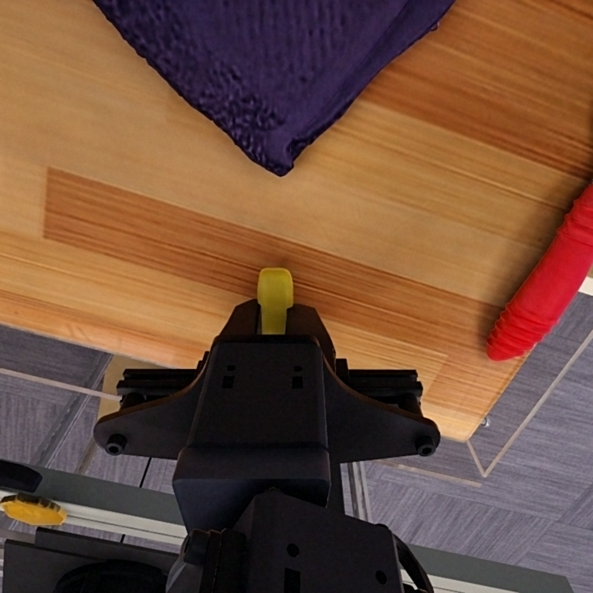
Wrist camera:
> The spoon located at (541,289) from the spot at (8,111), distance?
8.4 in
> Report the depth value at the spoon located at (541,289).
7.4 in
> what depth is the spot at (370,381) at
6.1 in
